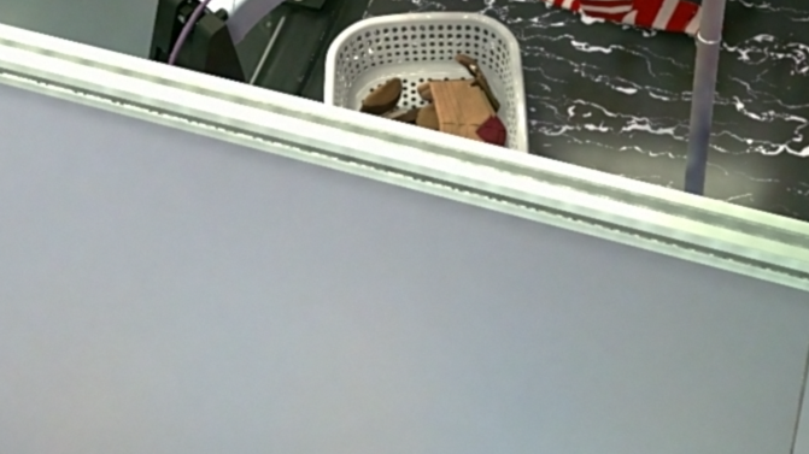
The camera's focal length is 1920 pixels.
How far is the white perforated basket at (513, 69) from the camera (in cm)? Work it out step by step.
Physical size ≈ 25.1 cm
Edge pixels: (334, 42), (524, 89)
Size in the image = sqrt((524 - 334)^2 + (89 - 42)^2) = 196 px
Distance from the camera = focal length * physical size / size in the image = 1920 * 25.1 / 196 = 245.9 cm
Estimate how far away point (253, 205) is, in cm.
139.0
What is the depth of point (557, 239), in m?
1.275
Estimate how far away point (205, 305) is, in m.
1.533
